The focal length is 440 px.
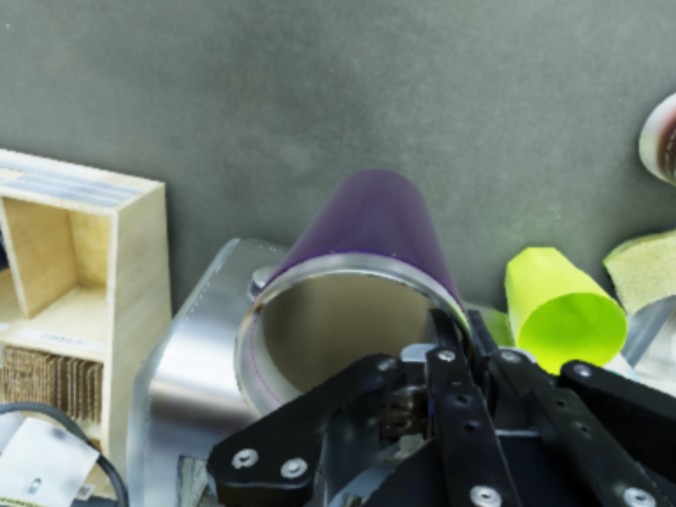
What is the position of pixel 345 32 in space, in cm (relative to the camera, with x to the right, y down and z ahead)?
(1.1, -17.5, 37.8)

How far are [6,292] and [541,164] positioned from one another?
0.539 meters

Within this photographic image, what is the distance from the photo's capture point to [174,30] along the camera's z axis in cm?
39.9

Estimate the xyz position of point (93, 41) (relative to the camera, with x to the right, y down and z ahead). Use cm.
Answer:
(-19.9, -17.4, 41.3)

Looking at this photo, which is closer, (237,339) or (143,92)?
(237,339)

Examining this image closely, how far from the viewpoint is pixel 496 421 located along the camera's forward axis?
11.3cm

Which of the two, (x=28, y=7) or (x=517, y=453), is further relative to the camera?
(x=28, y=7)

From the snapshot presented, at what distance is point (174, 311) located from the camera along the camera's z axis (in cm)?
52.2

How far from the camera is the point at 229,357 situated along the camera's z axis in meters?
0.311

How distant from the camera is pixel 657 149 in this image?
33.8 cm

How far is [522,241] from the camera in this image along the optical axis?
0.423 meters

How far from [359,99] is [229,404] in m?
0.271

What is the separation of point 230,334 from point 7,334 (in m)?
0.239

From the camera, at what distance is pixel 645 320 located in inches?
16.90

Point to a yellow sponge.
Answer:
[650,264]

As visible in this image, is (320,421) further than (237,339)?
No

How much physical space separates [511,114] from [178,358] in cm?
33.1

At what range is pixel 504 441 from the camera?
9.0cm
